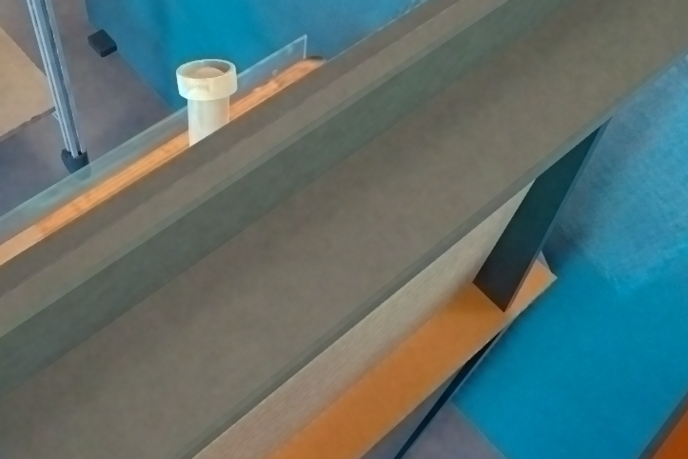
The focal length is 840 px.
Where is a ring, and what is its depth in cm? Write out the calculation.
Pixel: (226, 79)
Opposite edges: (178, 83), (236, 76)
Size in pixels = sqrt((236 - 178)**2 + (83 - 76)**2) = 58 px
True size ~ 3.9 cm
Distance from the camera = focal length * true size / size in pixels = 840 * 3.9 / 58 = 56.5 cm
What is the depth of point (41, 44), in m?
1.00
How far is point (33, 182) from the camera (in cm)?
125.5
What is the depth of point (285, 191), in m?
0.24
